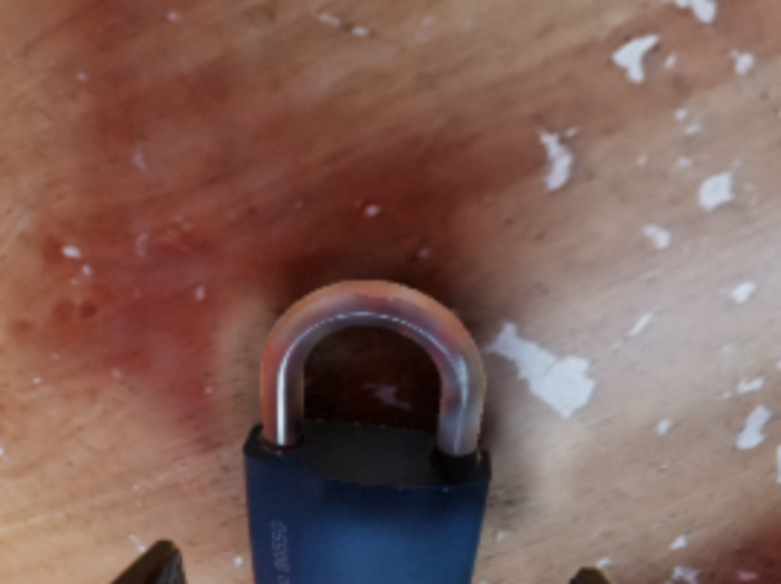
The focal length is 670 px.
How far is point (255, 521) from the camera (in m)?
0.096
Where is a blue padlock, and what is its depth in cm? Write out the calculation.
Pixel: (334, 518)
Endpoints: (243, 455), (491, 455)
Size in the image = 491 − 243 = 248 px
Actual size ≈ 3.7 cm
Depth = focal length × actual size / size in the image = 670 × 3.7 / 248 = 10.0 cm
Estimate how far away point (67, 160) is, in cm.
9.5
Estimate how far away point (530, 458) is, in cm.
10.5
